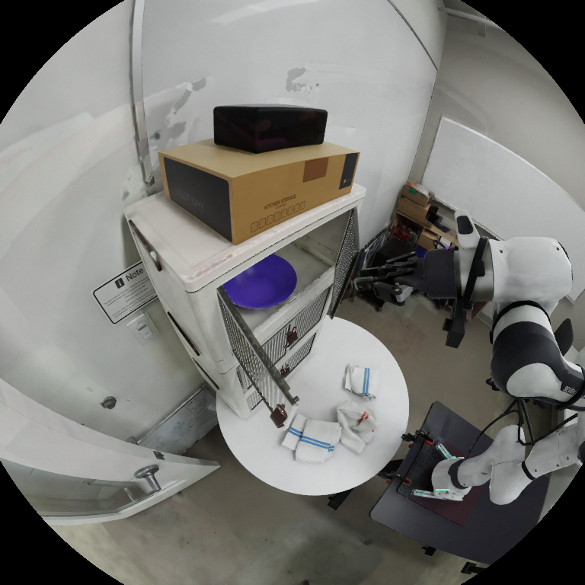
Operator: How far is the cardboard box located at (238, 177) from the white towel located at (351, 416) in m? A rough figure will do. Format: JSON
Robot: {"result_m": 0.93}
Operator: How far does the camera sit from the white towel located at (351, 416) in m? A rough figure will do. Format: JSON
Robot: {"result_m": 0.84}
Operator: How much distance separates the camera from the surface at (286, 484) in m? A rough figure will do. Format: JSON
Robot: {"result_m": 0.68}
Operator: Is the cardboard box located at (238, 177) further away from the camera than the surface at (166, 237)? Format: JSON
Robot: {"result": false}
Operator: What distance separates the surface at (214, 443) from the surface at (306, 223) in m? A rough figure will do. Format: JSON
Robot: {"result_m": 1.62}
